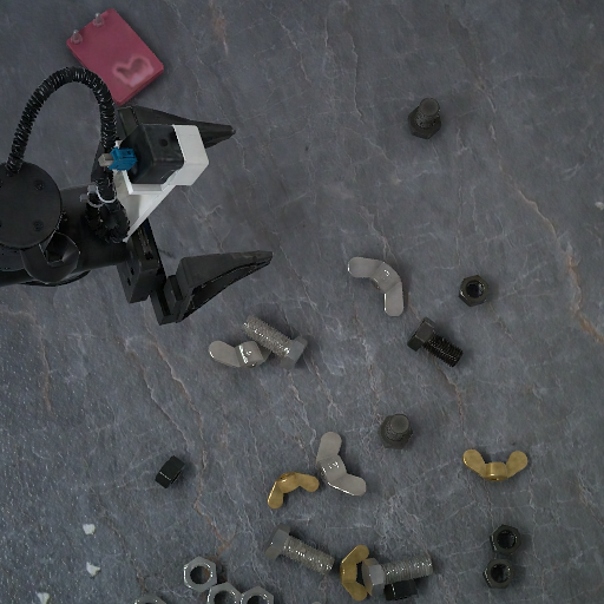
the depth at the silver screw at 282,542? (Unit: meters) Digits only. 1.44
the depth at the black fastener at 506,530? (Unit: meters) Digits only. 1.46
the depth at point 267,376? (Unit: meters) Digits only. 1.50
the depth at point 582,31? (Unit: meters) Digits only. 1.58
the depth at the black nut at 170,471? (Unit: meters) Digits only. 1.45
